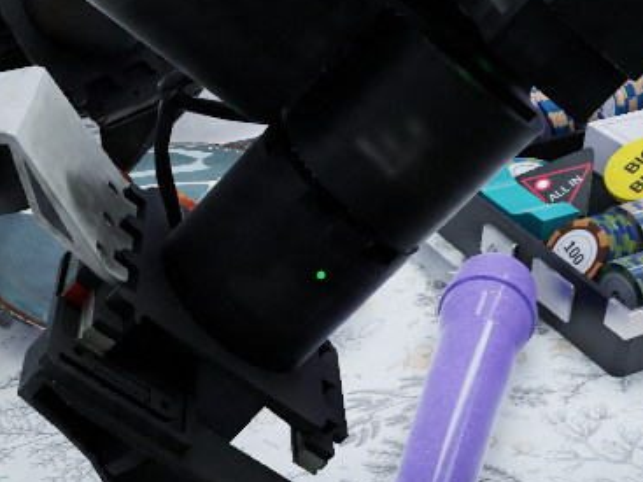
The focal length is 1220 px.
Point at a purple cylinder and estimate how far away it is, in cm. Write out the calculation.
Pixel: (468, 400)
Opposite edges: (408, 438), (483, 463)
Apparent size = √((483 − 408)² + (463 − 438)²) = 79 px
Real size ≈ 3.3 cm
Depth = focal length × real size ÷ apparent size = 1220 × 3.3 ÷ 79 = 51.0 cm
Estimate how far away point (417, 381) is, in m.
0.602
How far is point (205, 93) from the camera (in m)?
0.766
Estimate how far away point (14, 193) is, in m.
0.350
